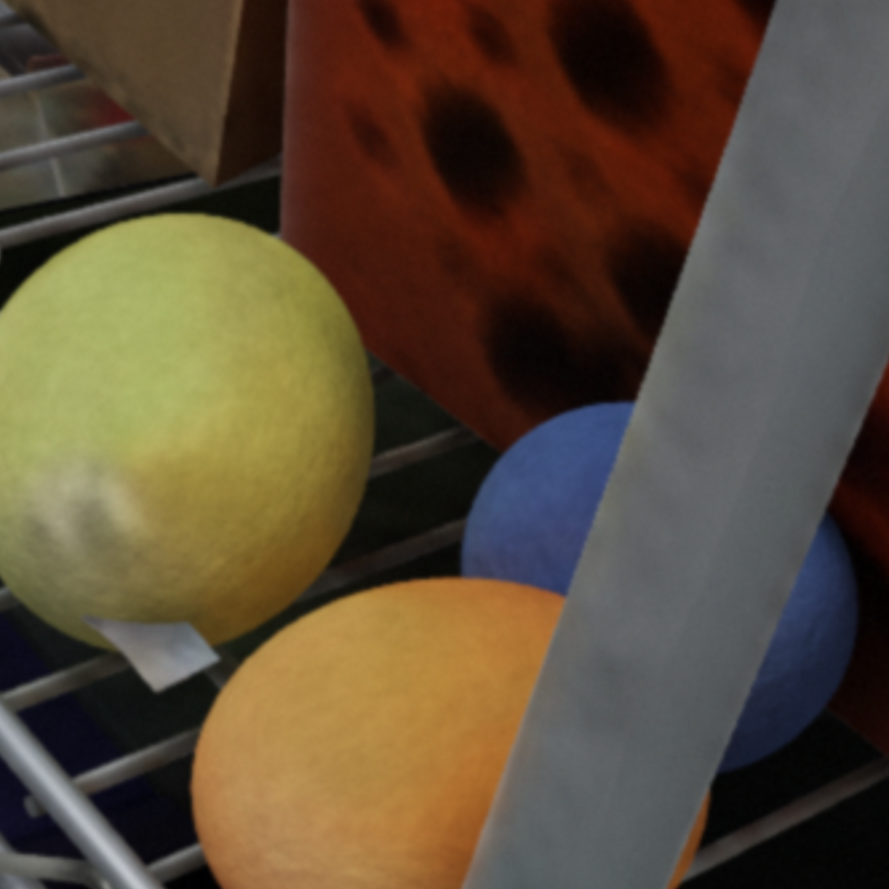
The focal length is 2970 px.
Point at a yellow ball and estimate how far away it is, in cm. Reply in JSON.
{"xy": [108, 372], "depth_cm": 45.0}
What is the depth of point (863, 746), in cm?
98.9
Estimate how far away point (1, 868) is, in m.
0.46
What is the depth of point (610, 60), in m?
0.46
